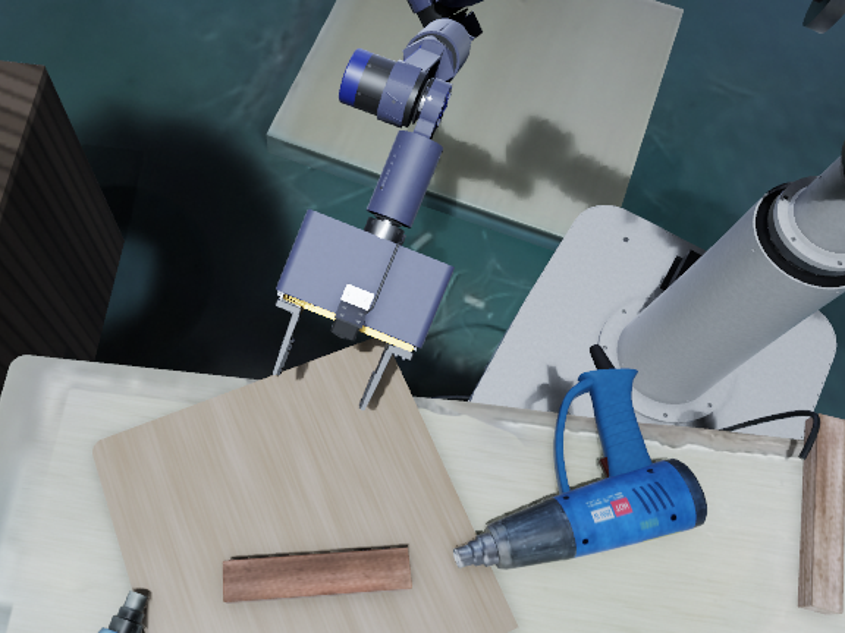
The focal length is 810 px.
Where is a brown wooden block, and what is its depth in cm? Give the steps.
Position in the image: (816, 478)
Edges: (820, 613), (824, 414)
Size in the image = √((824 − 820)² + (613 − 414)²) = 199 px
True size ≈ 21.5 cm
Distance = focal length × true size / size in the image = 810 × 21.5 / 199 = 87.5 cm
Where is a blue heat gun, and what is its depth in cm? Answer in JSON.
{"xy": [559, 535], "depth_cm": 81.7}
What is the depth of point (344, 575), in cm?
81.5
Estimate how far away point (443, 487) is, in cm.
88.0
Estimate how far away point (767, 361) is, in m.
1.523
